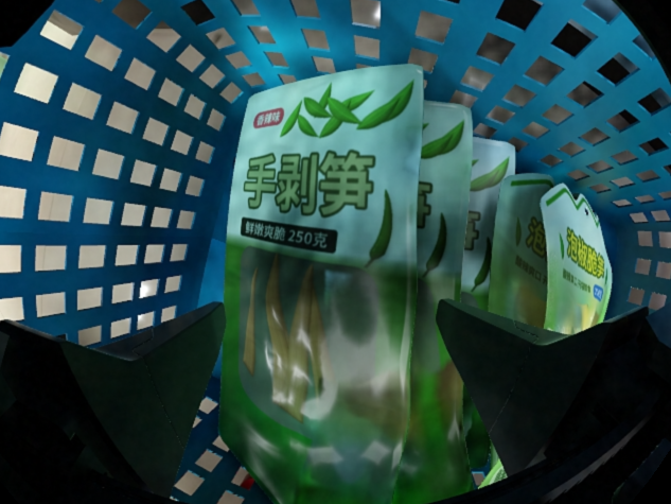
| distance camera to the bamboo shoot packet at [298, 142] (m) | 0.132 |
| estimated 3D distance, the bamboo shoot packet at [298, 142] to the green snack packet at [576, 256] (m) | 0.171 |
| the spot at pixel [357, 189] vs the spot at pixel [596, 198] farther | spot at pixel [596, 198] |
